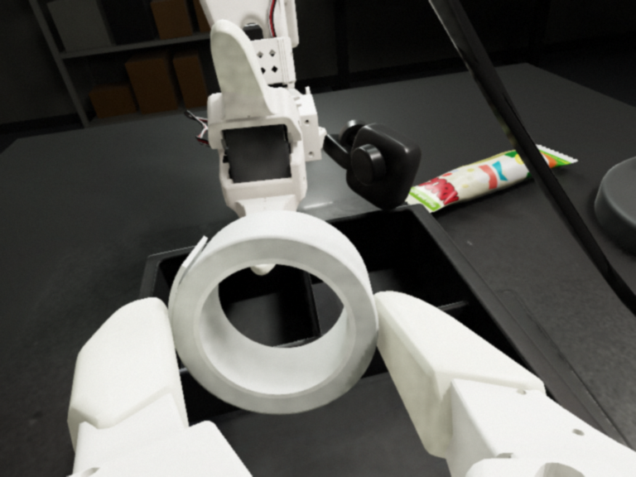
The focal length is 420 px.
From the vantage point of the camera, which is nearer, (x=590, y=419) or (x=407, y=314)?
(x=407, y=314)

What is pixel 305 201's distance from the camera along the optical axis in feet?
1.22

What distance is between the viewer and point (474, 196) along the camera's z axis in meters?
0.33

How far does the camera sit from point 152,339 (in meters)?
0.08

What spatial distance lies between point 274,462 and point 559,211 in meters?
0.16

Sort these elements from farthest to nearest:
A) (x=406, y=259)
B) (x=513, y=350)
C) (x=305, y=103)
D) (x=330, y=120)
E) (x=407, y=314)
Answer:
(x=330, y=120) > (x=406, y=259) > (x=305, y=103) > (x=513, y=350) > (x=407, y=314)

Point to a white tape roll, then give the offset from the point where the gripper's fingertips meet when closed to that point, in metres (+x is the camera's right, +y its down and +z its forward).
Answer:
(260,377), offset (-0.013, 0.017, -0.006)

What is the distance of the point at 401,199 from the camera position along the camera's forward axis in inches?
9.62

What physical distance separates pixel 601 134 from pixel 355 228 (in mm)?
320

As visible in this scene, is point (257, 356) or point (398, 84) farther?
point (398, 84)

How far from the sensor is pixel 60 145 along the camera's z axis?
0.55m

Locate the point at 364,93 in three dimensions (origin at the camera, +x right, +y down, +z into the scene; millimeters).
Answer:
(66, -205, 598)

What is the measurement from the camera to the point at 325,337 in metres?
0.12

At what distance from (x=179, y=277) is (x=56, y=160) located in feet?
1.70

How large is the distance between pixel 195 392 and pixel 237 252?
132 mm

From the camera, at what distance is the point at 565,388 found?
15.4 cm

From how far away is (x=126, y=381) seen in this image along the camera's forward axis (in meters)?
0.07

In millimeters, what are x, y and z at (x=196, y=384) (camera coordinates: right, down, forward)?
(-55, 67, 192)
